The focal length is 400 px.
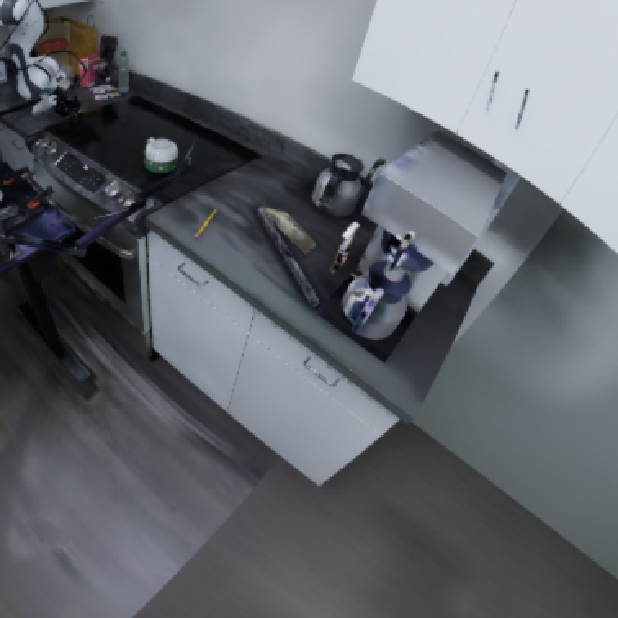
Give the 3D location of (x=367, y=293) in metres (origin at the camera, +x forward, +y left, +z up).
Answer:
(0.966, -0.140, 0.037)

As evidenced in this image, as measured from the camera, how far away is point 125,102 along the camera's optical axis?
1.594m

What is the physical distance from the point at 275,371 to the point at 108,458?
88.8 cm

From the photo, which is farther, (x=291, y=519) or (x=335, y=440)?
(x=291, y=519)

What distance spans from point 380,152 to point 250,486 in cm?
141.8

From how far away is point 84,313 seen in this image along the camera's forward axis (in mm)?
1879

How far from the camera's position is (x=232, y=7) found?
1.228 m

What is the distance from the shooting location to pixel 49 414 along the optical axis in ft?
4.924

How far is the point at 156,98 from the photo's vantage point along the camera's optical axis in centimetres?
167.0

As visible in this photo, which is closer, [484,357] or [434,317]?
[434,317]

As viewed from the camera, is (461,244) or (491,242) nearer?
(461,244)

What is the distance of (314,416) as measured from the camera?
1.264 m

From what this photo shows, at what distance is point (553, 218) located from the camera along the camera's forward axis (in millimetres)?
1112

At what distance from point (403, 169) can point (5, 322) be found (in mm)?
2028

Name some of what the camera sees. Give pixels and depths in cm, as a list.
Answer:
- coffee carafe (334, 200): 133.2 cm

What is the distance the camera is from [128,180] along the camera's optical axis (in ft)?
3.999

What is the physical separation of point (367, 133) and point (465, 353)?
3.133 ft

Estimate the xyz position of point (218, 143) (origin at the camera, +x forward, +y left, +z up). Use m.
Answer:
(1.503, 0.349, 0.672)
